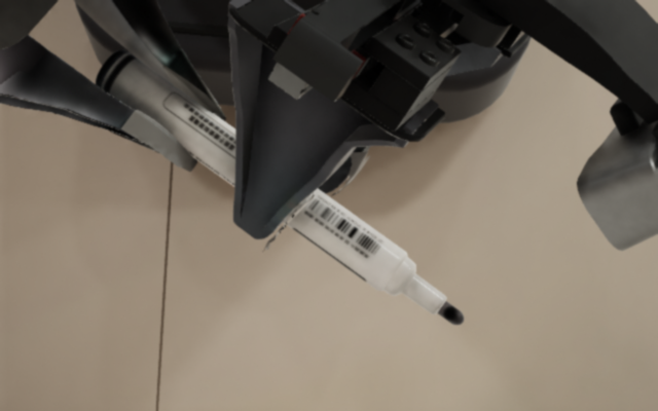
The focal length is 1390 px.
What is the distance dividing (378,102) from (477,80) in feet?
3.558

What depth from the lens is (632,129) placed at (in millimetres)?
376

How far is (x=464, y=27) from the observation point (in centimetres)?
35.7

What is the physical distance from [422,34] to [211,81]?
1.117 metres

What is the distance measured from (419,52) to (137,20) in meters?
0.107

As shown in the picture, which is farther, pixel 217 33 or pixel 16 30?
pixel 217 33

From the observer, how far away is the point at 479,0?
358 millimetres

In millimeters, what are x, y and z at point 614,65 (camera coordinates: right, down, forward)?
(72, -35, 350)

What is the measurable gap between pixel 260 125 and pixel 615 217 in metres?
0.106

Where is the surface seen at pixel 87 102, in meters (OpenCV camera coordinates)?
(-0.072, -0.031, 0.415)

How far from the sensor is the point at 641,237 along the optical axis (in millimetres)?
355

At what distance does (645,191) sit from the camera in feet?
1.131

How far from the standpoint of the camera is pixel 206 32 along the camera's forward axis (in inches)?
55.32

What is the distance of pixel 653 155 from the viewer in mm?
346

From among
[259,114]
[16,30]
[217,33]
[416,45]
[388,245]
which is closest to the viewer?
[16,30]

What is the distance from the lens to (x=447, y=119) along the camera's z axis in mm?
1529

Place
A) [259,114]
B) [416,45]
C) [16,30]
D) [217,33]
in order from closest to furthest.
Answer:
[16,30], [416,45], [259,114], [217,33]

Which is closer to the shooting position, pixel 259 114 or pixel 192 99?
pixel 259 114

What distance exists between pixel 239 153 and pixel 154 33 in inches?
1.98

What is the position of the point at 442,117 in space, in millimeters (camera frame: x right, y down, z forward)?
(30, -23, 368)

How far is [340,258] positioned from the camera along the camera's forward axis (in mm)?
425

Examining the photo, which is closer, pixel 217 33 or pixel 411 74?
pixel 411 74

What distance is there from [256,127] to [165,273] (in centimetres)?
111.7
